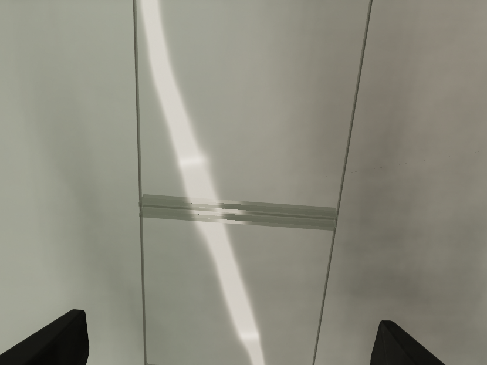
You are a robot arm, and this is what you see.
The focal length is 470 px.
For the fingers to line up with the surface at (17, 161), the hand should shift 2in left.
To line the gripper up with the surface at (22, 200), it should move 2in left and 1in up.
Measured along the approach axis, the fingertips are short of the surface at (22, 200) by 1in.
